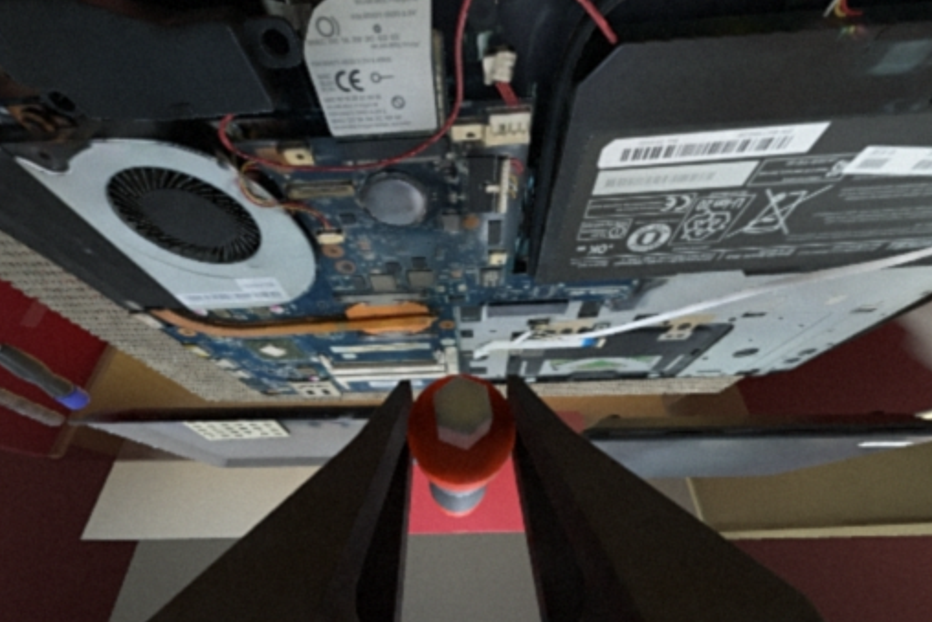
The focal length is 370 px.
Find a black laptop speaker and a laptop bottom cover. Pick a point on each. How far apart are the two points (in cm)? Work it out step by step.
Black laptop speaker: at (81, 52), depth: about 7.9 cm
Laptop bottom cover: at (292, 443), depth: about 44.6 cm
Difference in the image plane: about 24.9 cm
Depth difference = 44.6 - 7.9 = 36.7 cm
Distance = sqrt(difference in the image plane^2 + depth difference^2) = sqrt(24.9^2 + 36.7^2) = 44.3 cm
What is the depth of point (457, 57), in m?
0.082
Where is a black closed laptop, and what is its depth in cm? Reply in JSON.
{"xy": [879, 432], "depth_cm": 34.8}
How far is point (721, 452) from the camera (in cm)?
39.4
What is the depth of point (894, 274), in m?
0.168
